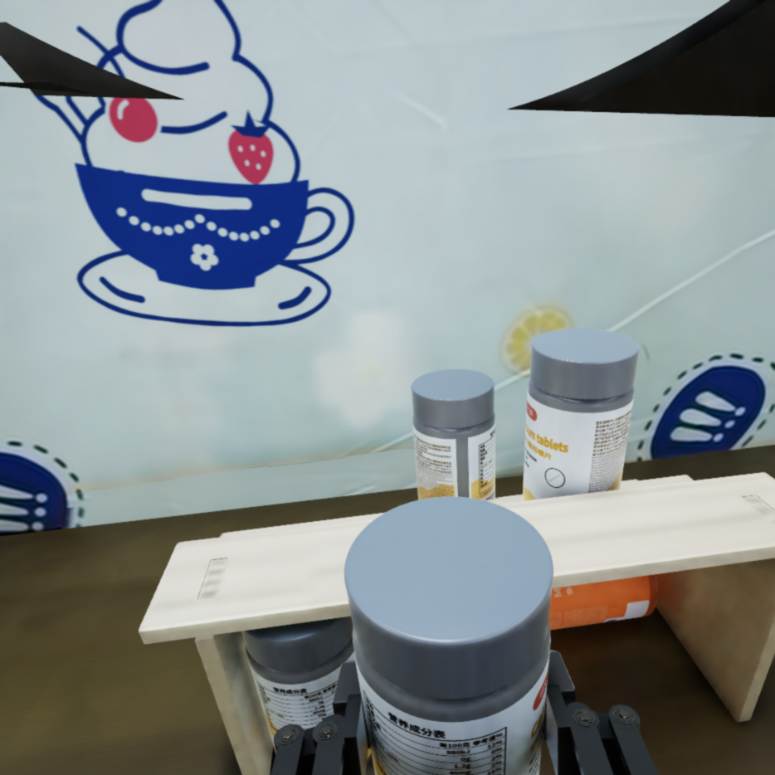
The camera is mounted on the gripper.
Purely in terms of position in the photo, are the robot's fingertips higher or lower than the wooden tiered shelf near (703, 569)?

lower

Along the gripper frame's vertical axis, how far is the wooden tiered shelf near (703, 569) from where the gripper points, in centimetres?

3.8 cm down

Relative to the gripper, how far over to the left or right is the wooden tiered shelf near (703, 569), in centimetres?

15.0 cm right

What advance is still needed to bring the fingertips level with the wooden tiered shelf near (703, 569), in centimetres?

roughly 12.1 cm

